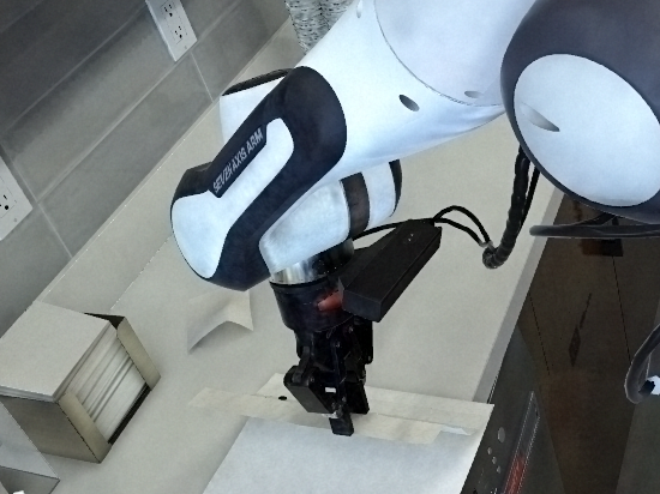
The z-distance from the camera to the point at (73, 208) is 132.5 centimeters.
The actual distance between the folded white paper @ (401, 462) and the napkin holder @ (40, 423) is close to 44.3 centimeters.
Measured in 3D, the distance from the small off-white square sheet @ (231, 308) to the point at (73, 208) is 27.7 centimeters.
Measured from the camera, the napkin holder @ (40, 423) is 112.8 centimeters away.
